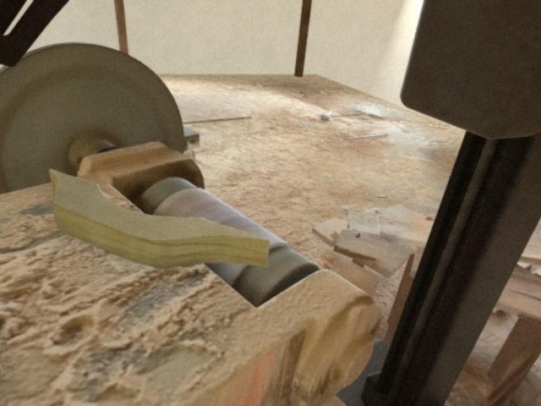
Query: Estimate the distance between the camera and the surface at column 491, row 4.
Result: Looks like 391 mm.
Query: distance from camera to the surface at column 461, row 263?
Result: 603 mm or so.
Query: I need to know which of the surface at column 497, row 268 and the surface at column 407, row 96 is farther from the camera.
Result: The more distant is the surface at column 497, row 268.
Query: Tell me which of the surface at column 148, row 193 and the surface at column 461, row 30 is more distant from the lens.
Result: the surface at column 461, row 30
